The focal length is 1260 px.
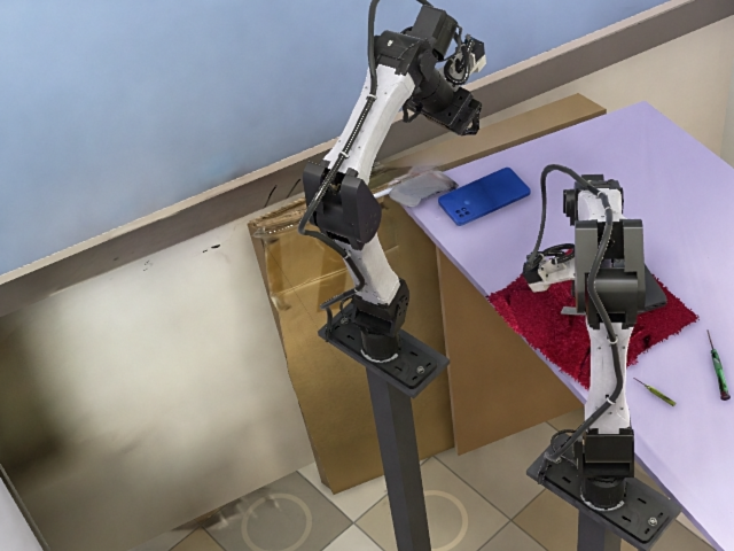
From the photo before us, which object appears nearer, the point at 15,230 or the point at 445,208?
the point at 15,230

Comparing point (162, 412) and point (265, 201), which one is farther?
point (162, 412)

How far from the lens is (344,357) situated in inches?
106.95

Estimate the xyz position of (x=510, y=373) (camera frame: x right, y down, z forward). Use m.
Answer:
(0.331, 0.225, 2.903)

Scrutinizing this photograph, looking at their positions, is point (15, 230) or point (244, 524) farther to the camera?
point (244, 524)

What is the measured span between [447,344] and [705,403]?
795 mm

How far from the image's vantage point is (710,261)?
7.346ft

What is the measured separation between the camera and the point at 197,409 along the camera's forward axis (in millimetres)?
2759

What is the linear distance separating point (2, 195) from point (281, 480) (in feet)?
3.898

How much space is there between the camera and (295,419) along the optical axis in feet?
9.659

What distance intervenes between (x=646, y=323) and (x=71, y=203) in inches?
40.25

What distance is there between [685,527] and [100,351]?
137.0 centimetres

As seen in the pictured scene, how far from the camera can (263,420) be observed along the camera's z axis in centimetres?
289.2

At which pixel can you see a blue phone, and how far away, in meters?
(499, 184), 2.404 meters

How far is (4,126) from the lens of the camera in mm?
2063

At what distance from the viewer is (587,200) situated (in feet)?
6.073

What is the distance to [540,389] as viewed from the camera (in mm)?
2995

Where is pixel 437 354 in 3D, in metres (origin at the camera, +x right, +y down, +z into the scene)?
(0.120, 0.134, 2.151)
